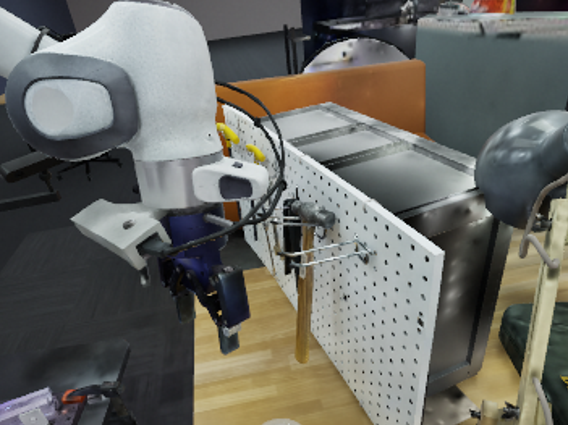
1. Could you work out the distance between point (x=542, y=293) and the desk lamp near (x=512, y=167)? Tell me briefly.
The distance of point (x=542, y=293) from the desk lamp near (x=512, y=167) is about 15.7 cm.
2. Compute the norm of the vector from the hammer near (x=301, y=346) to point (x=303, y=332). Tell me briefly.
The Euclidean distance from the hammer near (x=301, y=346) to point (x=303, y=332) measures 3.3 cm.
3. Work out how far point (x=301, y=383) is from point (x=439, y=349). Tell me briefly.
Going straight from point (x=301, y=383) to point (x=439, y=349) covers 26.5 cm.
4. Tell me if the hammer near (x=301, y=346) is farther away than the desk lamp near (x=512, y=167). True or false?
true
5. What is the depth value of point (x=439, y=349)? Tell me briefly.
The estimated depth of point (x=439, y=349) from the camera is 68.4 cm.
